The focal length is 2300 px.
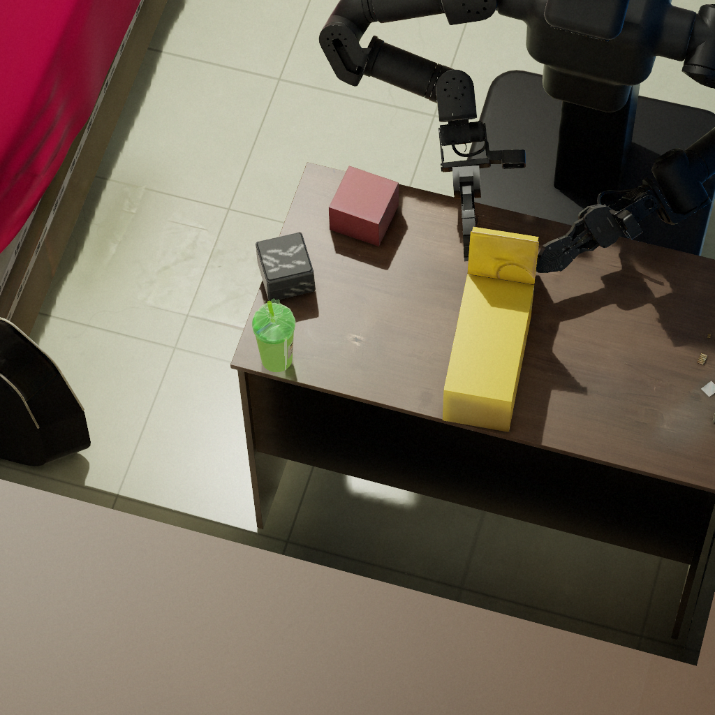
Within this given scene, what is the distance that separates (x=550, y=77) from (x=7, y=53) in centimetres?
124.7

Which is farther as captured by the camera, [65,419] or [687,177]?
[65,419]

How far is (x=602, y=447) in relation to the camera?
176.74 inches

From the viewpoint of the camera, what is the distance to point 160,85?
588.9cm

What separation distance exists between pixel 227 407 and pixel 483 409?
44.05 inches

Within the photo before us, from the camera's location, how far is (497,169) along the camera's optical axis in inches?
211.06

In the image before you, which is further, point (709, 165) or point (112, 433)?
point (112, 433)

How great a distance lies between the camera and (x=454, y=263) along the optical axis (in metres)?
4.703

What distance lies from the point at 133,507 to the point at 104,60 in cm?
104.7

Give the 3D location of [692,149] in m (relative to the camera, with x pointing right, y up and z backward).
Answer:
(0.678, 0.422, -4.646)

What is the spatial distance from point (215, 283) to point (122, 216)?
30.9 cm

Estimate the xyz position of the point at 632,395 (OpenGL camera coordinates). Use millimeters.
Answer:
(544, -75, -4545)

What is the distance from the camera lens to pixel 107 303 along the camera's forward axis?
5.569 m

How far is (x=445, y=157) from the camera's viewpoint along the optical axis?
18.914 feet

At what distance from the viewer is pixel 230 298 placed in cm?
557.1

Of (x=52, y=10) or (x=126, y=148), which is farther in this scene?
(x=126, y=148)

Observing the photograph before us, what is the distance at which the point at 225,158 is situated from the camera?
577.3cm
